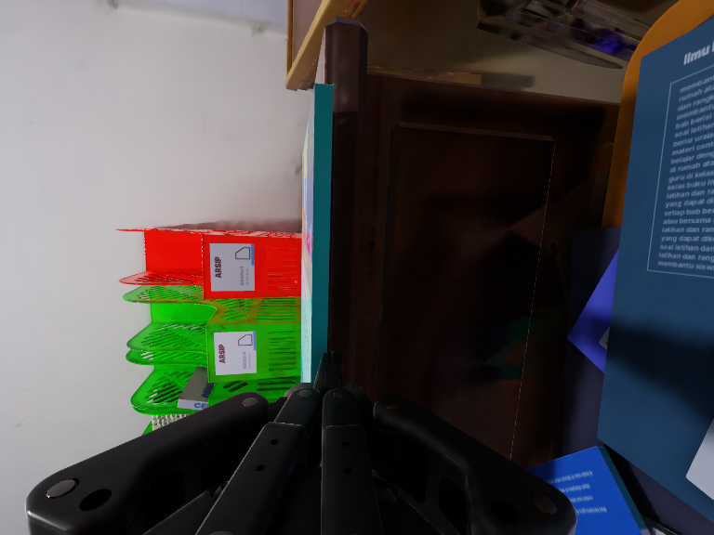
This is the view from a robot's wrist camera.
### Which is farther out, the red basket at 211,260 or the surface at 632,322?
The red basket at 211,260

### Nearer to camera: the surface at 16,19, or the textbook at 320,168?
The textbook at 320,168

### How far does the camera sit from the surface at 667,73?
About 0.173 m

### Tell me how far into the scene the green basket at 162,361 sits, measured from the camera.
About 0.507 m

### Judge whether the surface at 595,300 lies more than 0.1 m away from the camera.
Yep

